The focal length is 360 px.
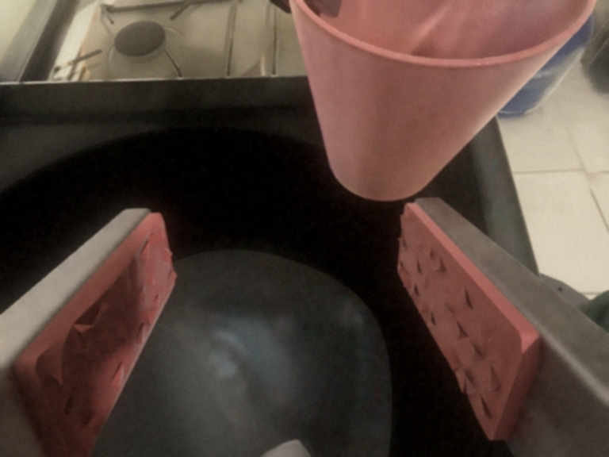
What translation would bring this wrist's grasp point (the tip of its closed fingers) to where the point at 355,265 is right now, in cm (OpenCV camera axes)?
(6.2, 3.9, 33.2)

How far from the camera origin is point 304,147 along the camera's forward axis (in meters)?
0.32

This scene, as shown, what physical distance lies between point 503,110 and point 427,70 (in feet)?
5.04

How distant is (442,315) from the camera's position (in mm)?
55

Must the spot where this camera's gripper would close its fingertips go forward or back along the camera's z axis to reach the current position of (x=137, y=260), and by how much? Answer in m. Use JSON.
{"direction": "back", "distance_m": 0.017}

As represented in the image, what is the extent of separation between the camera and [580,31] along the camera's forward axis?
3.669ft

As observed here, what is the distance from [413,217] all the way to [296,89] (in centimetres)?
29.5

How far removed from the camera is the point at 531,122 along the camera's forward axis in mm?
1438

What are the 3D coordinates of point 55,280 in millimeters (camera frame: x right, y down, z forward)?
(-33, 7, 47)

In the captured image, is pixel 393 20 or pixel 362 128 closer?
pixel 362 128

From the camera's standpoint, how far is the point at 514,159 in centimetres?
136.6

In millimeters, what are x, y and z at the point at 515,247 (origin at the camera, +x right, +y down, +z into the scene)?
(154, 14, 259)

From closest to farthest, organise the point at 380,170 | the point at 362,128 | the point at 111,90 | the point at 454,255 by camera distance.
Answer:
the point at 454,255 < the point at 362,128 < the point at 380,170 < the point at 111,90

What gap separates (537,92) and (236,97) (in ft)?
4.42

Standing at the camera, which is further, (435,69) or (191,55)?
(191,55)

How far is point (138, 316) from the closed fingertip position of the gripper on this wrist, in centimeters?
3.1

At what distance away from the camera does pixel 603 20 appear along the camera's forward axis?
4.637ft

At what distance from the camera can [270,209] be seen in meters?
0.40

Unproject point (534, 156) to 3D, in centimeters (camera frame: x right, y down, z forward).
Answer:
(88.5, -27.6, 136.6)

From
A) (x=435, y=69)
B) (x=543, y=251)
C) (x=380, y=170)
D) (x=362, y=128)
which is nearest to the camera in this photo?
(x=435, y=69)

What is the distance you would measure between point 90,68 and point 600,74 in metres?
1.84

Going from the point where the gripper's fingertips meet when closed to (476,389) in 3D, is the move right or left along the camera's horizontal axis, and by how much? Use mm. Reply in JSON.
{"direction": "right", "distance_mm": 26}

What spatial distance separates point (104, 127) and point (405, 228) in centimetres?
35.9

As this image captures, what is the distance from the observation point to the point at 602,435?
30 mm

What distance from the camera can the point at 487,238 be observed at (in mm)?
56

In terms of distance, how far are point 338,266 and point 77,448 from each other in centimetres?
39.4
